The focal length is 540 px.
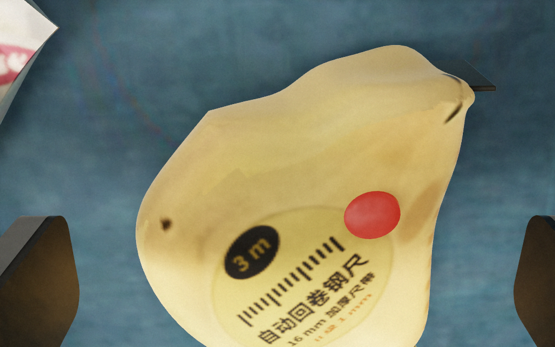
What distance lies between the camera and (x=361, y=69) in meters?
0.115

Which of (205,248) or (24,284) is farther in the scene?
(205,248)

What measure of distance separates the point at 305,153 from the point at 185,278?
37mm

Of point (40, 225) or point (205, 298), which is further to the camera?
point (205, 298)

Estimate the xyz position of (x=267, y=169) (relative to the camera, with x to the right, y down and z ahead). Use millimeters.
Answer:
(-2, -1, 102)

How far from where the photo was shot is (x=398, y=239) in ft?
0.364

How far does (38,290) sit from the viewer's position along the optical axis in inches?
3.48

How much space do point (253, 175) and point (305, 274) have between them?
0.92 inches

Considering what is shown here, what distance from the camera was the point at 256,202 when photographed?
104 millimetres

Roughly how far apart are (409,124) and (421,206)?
20 mm

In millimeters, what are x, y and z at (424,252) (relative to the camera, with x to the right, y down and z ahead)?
(32, 17, 117)

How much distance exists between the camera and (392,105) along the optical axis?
3.84 inches

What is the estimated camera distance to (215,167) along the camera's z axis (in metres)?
0.104

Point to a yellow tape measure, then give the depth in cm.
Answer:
(284, 264), 10.8 cm

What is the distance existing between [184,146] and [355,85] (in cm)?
3.7

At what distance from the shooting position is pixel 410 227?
0.111 metres

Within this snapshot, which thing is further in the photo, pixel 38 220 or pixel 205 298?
pixel 205 298

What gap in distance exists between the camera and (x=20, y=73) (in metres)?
0.114
